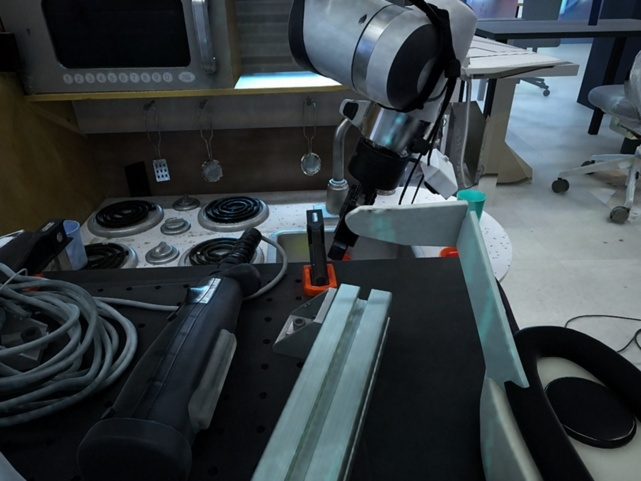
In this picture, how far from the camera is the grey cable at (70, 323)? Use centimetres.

29.9

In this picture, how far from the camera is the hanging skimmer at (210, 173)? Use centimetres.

84.8

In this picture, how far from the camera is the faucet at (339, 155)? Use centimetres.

75.9

